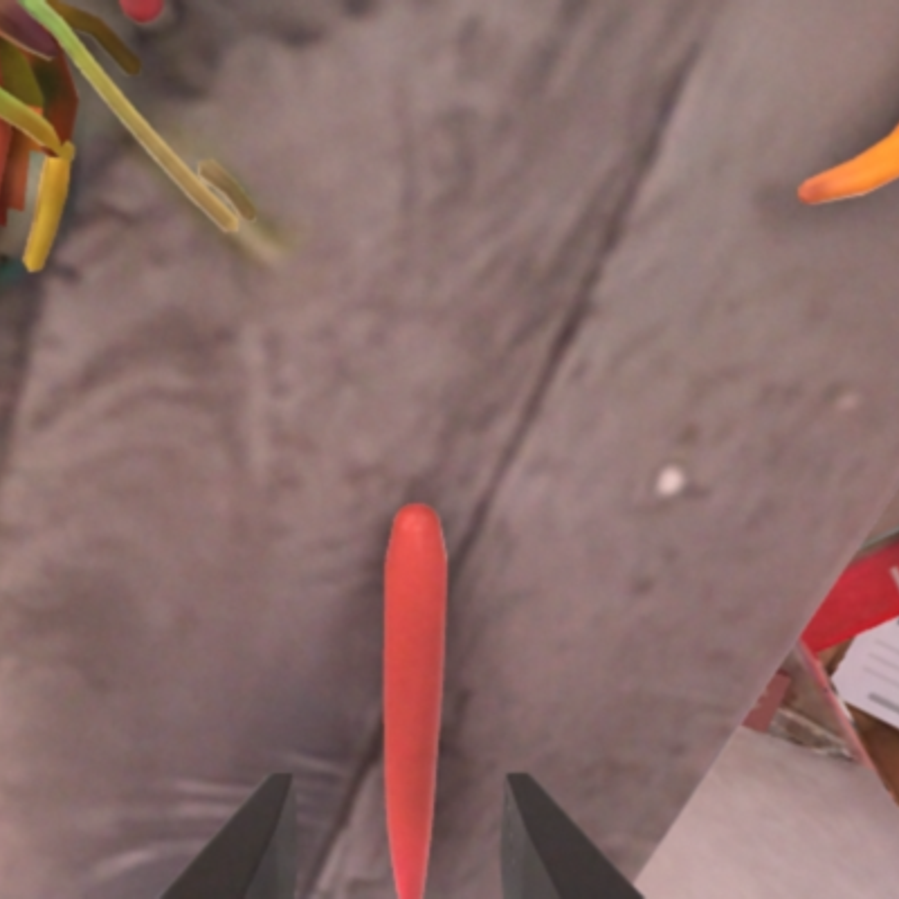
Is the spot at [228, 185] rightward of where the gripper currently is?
no

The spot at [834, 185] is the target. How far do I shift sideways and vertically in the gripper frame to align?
right by 1.8 inches, up by 2.9 inches

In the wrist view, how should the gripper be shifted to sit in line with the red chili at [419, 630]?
right by 0.1 inches, up by 0.8 inches

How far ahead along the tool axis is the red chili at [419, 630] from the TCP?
around 0.4 inches

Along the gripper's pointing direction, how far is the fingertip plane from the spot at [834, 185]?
around 0.3 inches

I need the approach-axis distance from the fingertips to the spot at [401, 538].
around 0.4 inches

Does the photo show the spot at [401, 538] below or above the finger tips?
above

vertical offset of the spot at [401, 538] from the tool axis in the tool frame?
up by 1.3 inches

